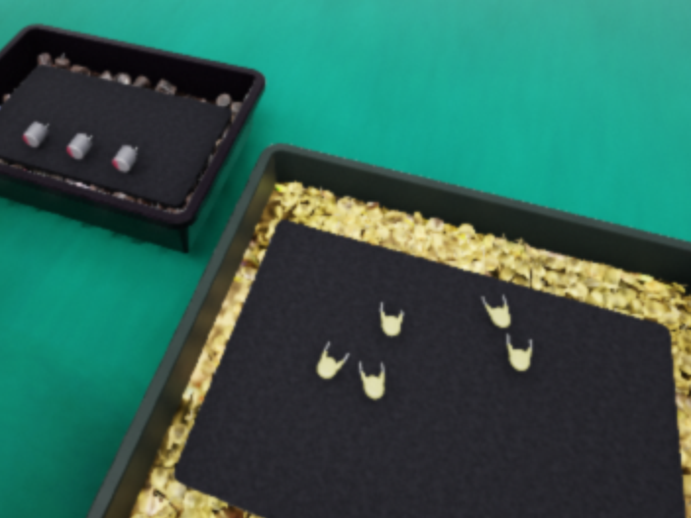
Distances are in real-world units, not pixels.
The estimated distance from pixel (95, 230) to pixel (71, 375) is 7.1cm.
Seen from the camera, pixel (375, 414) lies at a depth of 19.2cm.
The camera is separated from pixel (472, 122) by 30.9cm.
